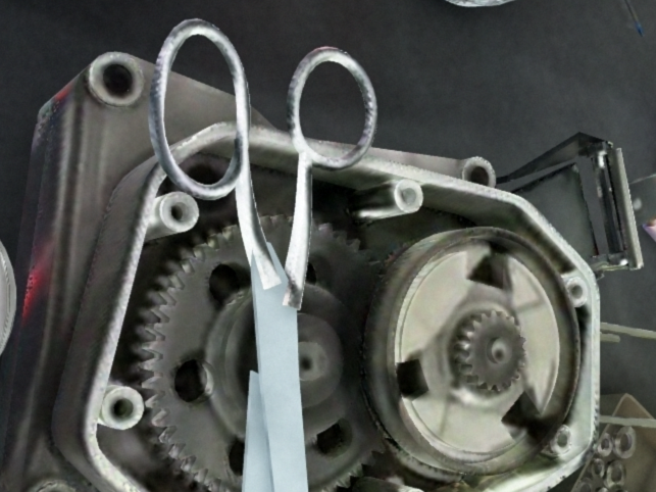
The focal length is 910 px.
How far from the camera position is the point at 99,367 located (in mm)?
241

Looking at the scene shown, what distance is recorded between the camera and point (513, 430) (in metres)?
0.32

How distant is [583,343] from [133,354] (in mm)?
162

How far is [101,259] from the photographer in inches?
10.43

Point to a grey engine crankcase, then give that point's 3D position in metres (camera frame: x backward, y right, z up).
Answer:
(434, 315), at (-0.298, 0.035, -0.023)

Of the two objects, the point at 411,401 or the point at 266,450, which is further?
the point at 411,401

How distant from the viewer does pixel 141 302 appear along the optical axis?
27.9 cm

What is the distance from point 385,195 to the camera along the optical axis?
0.30m

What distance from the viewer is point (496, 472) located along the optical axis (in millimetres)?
302

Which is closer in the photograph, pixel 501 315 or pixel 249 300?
pixel 249 300

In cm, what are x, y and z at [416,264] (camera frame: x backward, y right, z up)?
(-29.2, 2.9, -0.6)

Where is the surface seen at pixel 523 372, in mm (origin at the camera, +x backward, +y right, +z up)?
(-315, 69, -44)

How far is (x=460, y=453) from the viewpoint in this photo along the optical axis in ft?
1.00

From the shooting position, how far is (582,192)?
397 mm

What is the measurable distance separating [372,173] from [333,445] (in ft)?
0.30

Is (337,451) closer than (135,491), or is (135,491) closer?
(135,491)

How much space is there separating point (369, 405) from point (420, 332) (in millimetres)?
31

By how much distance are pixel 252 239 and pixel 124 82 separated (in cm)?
6.6

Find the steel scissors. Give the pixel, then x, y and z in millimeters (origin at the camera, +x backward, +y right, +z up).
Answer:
[273,432], at (-258, -15, -53)
